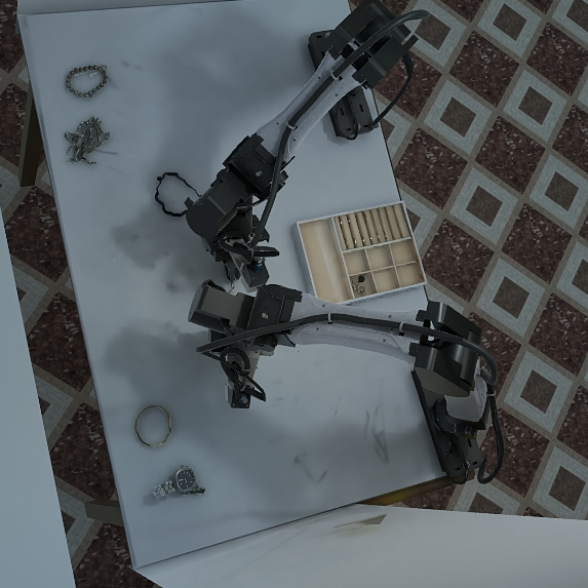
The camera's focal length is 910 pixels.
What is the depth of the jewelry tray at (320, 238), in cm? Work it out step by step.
Physical span ≈ 15.8 cm
Edges: (348, 211), (369, 298)
Span in pixels = √((369 - 348)² + (298 - 211)²) = 89 px
Distance = focal length × physical span / span in pixels = 910 × 15.8 / 89 = 161.6 cm
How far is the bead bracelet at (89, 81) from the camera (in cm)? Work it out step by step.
Physical span ≈ 6.7 cm
Edges: (65, 81), (106, 81)
Span in pixels = 106 - 65 = 41 px
Distance = focal length × physical span / span in pixels = 910 × 6.7 / 41 = 148.7 cm
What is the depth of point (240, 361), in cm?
138.9
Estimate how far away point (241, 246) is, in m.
1.395
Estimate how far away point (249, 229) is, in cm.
143.1
